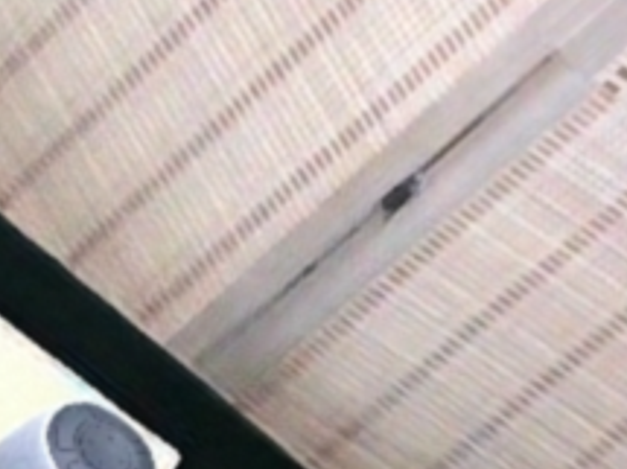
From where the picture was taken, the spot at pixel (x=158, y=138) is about 13.1 ft away.
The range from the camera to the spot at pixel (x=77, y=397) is 12.2 ft.
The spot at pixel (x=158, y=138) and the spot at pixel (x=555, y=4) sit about 1.4 ft from each other.
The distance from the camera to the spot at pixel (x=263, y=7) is 12.8 ft.
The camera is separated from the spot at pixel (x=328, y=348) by 13.0 ft.
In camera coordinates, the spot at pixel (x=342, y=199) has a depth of 12.7 ft.
